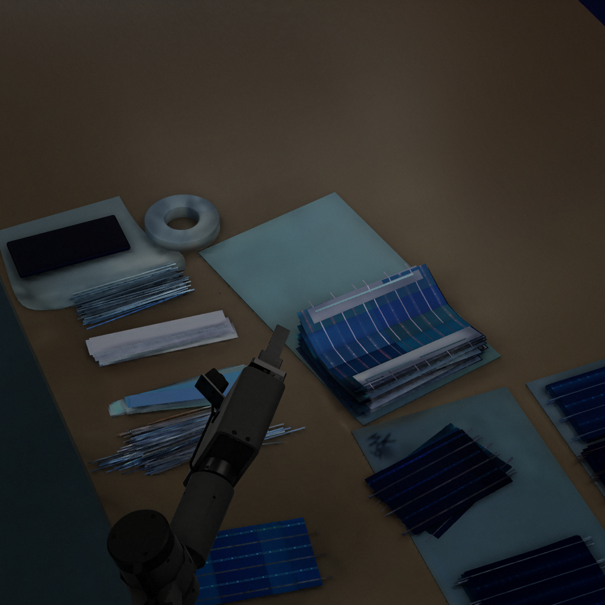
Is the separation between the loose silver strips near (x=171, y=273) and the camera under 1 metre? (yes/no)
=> No
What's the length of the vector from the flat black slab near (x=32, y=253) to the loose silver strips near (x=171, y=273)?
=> 0.22 metres
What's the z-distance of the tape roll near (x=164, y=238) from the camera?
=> 2.26 metres
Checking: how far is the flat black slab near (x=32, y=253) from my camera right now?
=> 2.25 metres
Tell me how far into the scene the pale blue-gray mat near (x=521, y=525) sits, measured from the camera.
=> 1.89 metres
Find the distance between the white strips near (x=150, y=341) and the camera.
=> 2.12 metres
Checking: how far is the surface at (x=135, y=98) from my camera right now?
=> 2.56 metres
